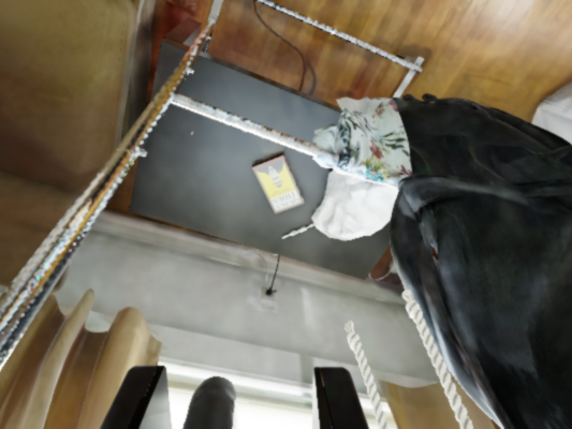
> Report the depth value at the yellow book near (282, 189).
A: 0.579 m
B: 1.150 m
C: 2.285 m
B
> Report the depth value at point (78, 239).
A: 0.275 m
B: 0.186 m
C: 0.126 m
A
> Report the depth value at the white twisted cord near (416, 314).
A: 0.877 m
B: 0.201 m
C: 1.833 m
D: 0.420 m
D
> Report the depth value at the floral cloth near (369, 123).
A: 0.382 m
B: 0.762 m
B
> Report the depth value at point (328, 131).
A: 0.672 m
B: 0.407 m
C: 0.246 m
A
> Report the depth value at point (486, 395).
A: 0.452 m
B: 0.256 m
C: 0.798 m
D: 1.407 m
A
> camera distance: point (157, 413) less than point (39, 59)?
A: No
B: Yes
B
